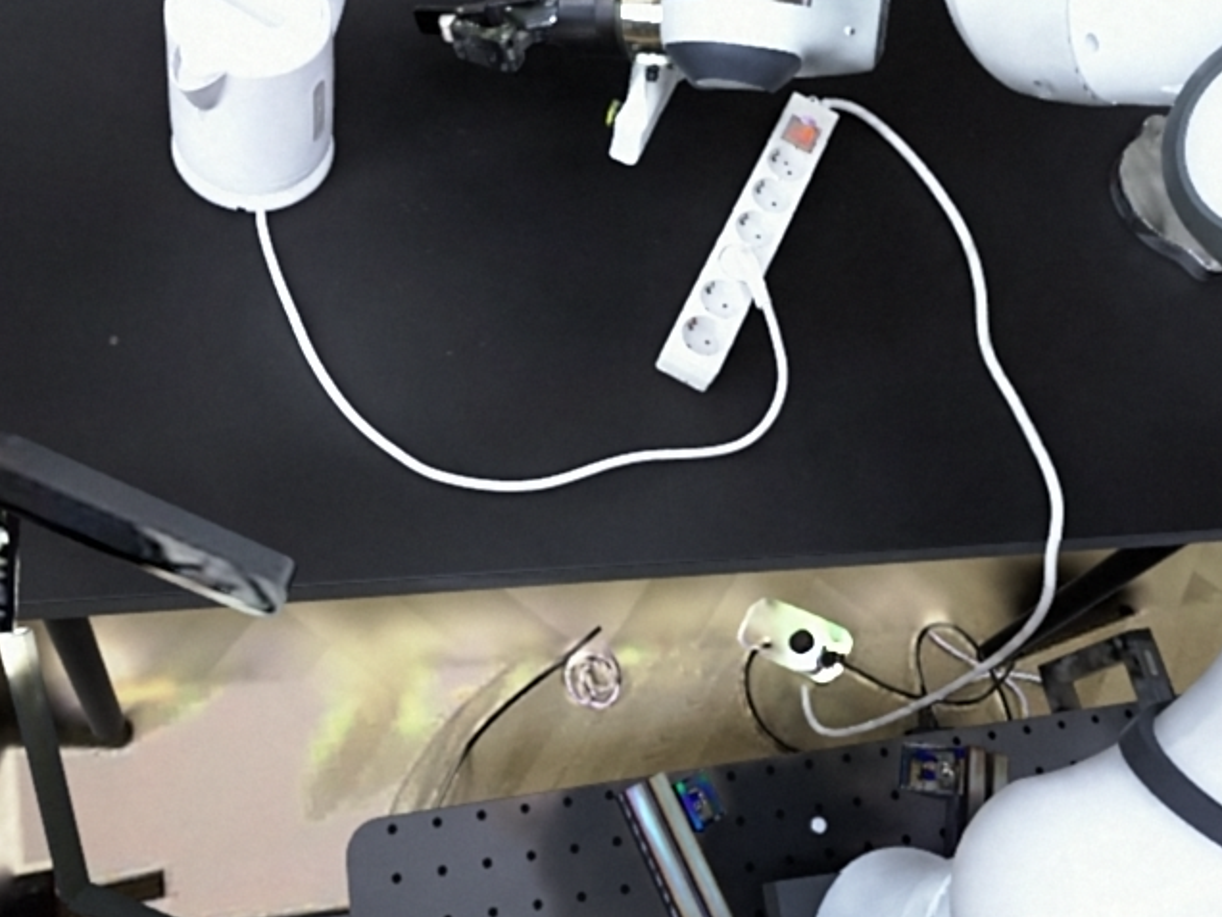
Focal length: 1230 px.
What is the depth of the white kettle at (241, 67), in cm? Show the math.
True size ≈ 12.4 cm
Edge pixels: (169, 67), (332, 67)
Apparent size = 332 − 169 = 163 px
Depth = focal length × true size ÷ apparent size = 1230 × 12.4 ÷ 163 = 93.6 cm
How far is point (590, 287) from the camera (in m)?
1.085
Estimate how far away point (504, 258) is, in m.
1.081
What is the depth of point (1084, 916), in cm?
45.9
